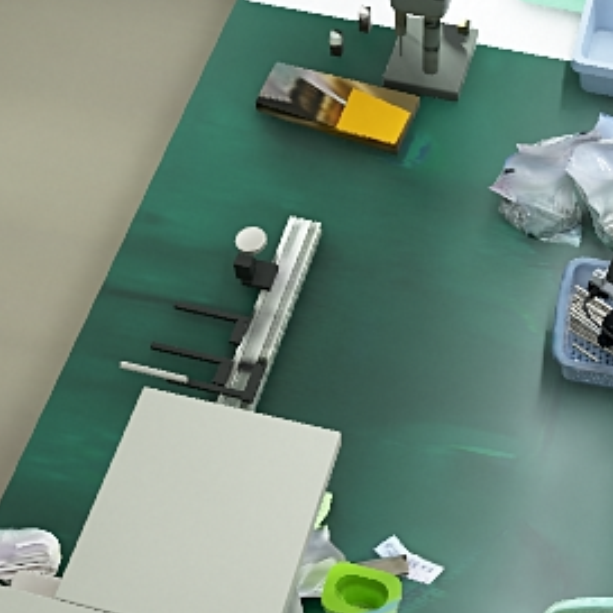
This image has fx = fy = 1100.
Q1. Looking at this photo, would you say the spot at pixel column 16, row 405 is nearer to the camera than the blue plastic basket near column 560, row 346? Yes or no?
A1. No.

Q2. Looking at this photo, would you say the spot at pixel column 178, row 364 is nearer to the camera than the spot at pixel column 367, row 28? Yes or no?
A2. Yes.

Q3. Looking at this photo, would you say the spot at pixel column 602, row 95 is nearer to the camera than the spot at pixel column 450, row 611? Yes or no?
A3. No.

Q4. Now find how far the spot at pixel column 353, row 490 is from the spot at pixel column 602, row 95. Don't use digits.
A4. Three feet.

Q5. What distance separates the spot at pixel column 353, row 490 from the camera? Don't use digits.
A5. Six feet.

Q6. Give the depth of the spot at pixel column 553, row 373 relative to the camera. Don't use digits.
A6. Six feet.

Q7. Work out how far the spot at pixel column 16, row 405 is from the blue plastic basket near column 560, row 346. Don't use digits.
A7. Five feet.

